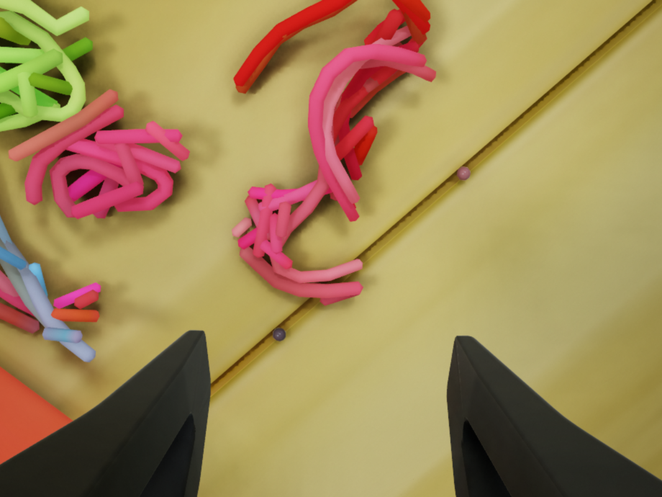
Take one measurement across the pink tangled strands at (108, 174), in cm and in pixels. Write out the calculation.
True size: about 3.7 cm
Edges: (72, 115), (130, 210)
Apparent size = sqrt((130 - 72)^2 + (210 - 115)^2) = 111 px
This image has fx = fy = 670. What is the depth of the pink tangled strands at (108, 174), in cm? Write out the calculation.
Depth = focal length * true size / apparent size = 670 * 3.7 / 111 = 22.3 cm
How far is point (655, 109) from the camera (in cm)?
28.8
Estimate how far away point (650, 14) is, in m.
0.271
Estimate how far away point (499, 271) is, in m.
0.297
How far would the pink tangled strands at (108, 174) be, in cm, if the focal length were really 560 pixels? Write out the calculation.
Depth = focal length * true size / apparent size = 560 * 3.7 / 111 = 18.7 cm
